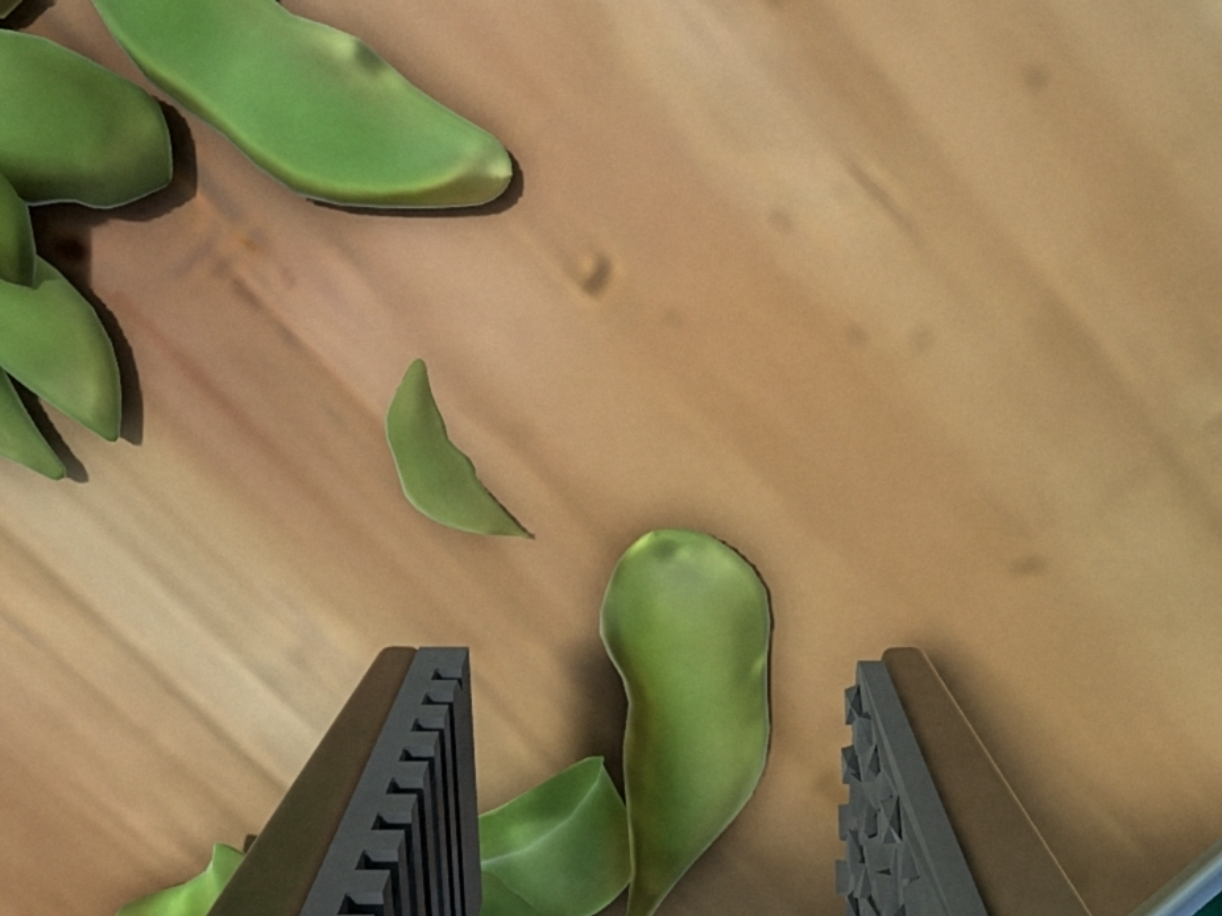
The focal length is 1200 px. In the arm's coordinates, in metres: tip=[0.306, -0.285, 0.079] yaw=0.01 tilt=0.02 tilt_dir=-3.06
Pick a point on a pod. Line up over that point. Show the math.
Pod: pixel (355, 125)
Where the gripper would land: (657, 624)
Error right in the picture ~ -0.029 m
Error up in the picture ~ 0.051 m
Picture right, in the arm's axes = (cos(yaw), sin(yaw)) = (cos(0.01), sin(0.01)) = (1.000, 0.010)
Picture up, in the arm's axes = (-sin(yaw), cos(yaw)) = (-0.010, 1.000)
Move = error right * picture right + error up * picture up = -0.029 * (1.000, 0.010) + 0.051 * (-0.010, 1.000) = (-0.030, 0.051) m
Target = tip + move = (0.306, -0.285) + (-0.030, 0.051) = (0.276, -0.234) m
Distance to move = sqrt((-0.030)**2 + 0.051**2) = 0.059 m
Already lined up (within 0.02 m)? 0.059 >= 0.02, so no
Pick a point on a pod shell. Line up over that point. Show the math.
Pod shell: pixel (703, 682)
Where the gripper would land: (657, 624)
Error right in the picture ~ 0.005 m
Error up in the picture ~ -0.007 m
Picture right, in the arm's axes = (cos(yaw), sin(yaw)) = (cos(0.01), sin(0.01)) = (1.000, 0.010)
Picture up, in the arm's axes = (-sin(yaw), cos(yaw)) = (-0.010, 1.000)
Move = error right * picture right + error up * picture up = 0.005 * (1.000, 0.010) + (-0.007) * (-0.010, 1.000) = (0.005, -0.007) m
Target = tip + move = (0.306, -0.285) + (0.005, -0.007) = (0.311, -0.292) m
Distance to move = sqrt(0.005**2 + (-0.007)**2) = 0.009 m
Already lined up (within 0.02 m)? 0.009 < 0.02, so yes
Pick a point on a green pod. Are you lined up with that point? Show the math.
Green pod: pixel (61, 149)
Where the gripper would land: (657, 624)
Error right in the picture ~ -0.058 m
Error up in the picture ~ 0.049 m
Picture right, in the arm's axes = (cos(yaw), sin(yaw)) = (cos(0.01), sin(0.01)) = (1.000, 0.010)
Picture up, in the arm's axes = (-sin(yaw), cos(yaw)) = (-0.010, 1.000)
Move = error right * picture right + error up * picture up = -0.058 * (1.000, 0.010) + 0.049 * (-0.010, 1.000) = (-0.058, 0.048) m
Target = tip + move = (0.306, -0.285) + (-0.058, 0.048) = (0.248, -0.237) m
Distance to move = sqrt((-0.058)**2 + 0.048**2) = 0.075 m
Lined up (within 0.02 m)? 0.075 >= 0.02, so no
